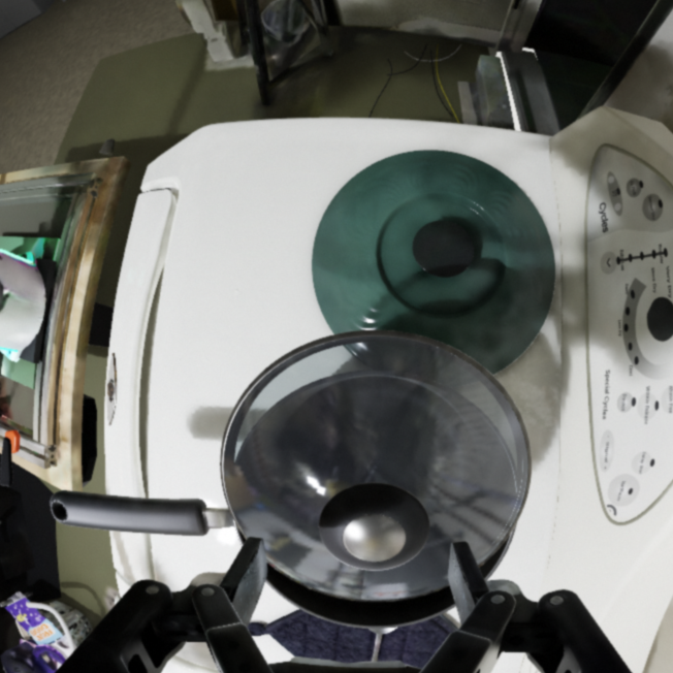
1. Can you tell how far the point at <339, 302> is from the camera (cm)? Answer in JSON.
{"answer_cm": 33.9}
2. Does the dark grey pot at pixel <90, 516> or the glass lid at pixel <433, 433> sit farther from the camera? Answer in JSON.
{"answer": "dark grey pot"}
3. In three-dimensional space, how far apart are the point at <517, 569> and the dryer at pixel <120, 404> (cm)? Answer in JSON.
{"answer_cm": 47.8}
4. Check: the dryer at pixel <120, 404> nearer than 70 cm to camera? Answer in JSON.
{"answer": true}
